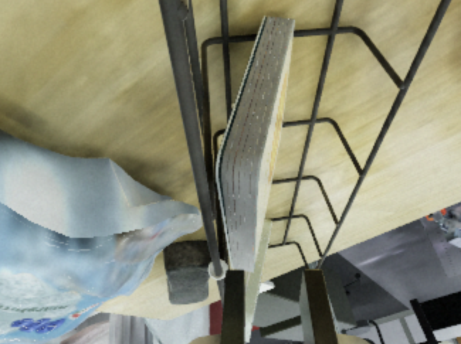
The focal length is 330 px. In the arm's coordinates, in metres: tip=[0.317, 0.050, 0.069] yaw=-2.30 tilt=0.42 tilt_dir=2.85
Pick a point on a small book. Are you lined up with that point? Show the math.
Small book: at (250, 197)
Going straight down, the gripper lands at: (258, 226)
Error right in the image ≈ -0.005 m
Error up in the image ≈ 0.033 m
Image right, in the arm's axes = (cos(yaw), sin(yaw)) = (cos(-2.30), sin(-2.30)) = (-0.666, -0.746)
Image up, in the arm's axes = (-sin(yaw), cos(yaw)) = (0.746, -0.666)
Move = error right * image right + error up * image up = -0.005 * (-0.666, -0.746) + 0.033 * (0.746, -0.666) = (0.028, -0.018) m
Target = tip + move = (0.317, 0.050) + (0.028, -0.018) = (0.345, 0.032) m
Distance to move = sqrt(0.028^2 + (-0.018)^2) = 0.033 m
Lined up (within 0.02 m)? 0.033 >= 0.02, so no
